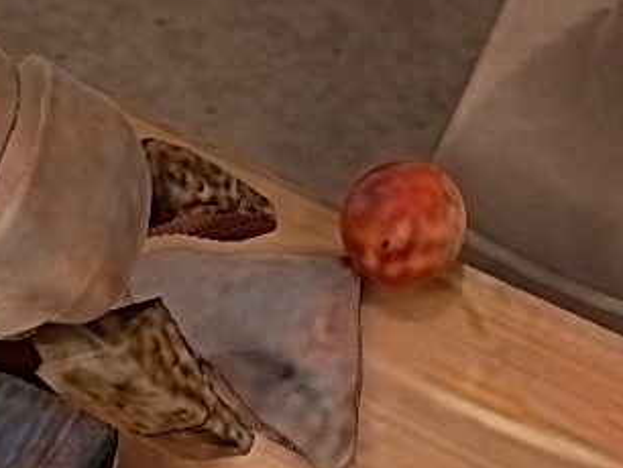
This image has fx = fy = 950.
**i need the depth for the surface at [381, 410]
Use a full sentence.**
Seen from the camera, the surface at [381, 410] lies at a depth of 52.8 centimeters.

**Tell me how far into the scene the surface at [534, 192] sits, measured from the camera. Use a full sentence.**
From the viewpoint of this photo, the surface at [534, 192] is 82.0 centimeters away.

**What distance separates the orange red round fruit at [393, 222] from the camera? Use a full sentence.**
The distance between the lens and the orange red round fruit at [393, 222] is 51.4 centimeters.

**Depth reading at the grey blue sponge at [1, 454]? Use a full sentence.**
The distance from the camera to the grey blue sponge at [1, 454] comes out to 42.1 centimeters.

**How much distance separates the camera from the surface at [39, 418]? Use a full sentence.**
The surface at [39, 418] sits 42.2 centimeters from the camera.

